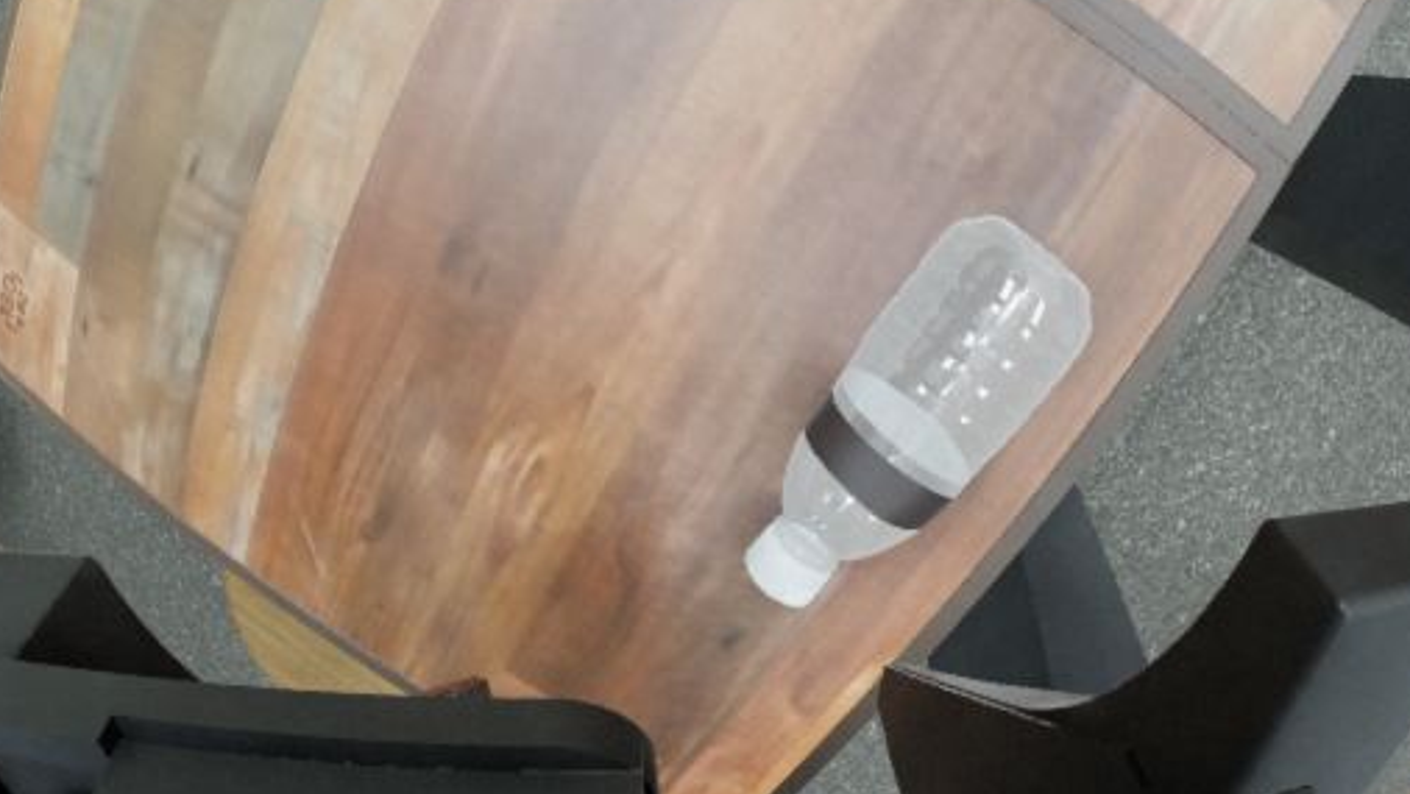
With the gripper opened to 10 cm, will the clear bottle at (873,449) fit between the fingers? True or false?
true

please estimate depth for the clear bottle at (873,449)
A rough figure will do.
about 29 cm

